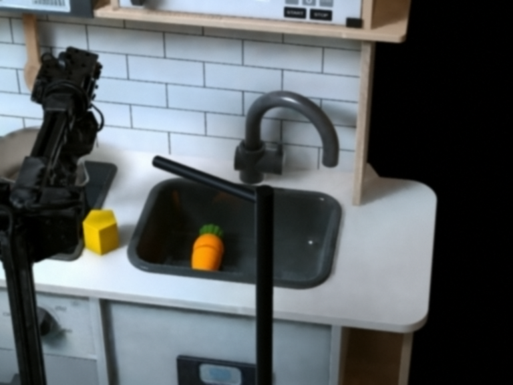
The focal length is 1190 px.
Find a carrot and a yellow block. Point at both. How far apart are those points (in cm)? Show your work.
Carrot: at (204, 257), depth: about 145.2 cm
Yellow block: at (95, 235), depth: about 139.6 cm
Difference across the image: about 12.9 cm
Depth difference = 145.2 - 139.6 = 5.6 cm
Straight-line distance = sqrt(difference across the image^2 + depth difference^2) = sqrt(12.9^2 + 5.6^2) = 14.1 cm
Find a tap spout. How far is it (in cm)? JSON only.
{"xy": [325, 133], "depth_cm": 142.2}
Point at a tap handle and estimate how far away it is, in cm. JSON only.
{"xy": [281, 156], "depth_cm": 150.1}
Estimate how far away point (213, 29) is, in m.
1.446
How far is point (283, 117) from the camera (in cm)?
150.7
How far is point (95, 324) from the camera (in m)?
1.401
